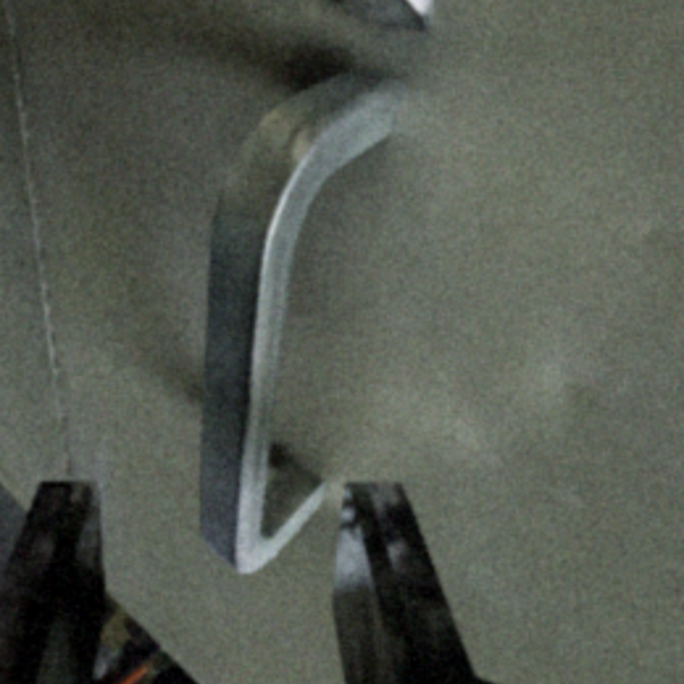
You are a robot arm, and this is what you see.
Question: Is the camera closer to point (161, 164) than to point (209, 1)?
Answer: no

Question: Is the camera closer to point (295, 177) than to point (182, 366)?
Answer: yes

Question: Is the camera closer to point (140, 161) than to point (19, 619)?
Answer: no

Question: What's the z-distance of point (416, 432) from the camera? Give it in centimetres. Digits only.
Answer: 12.3

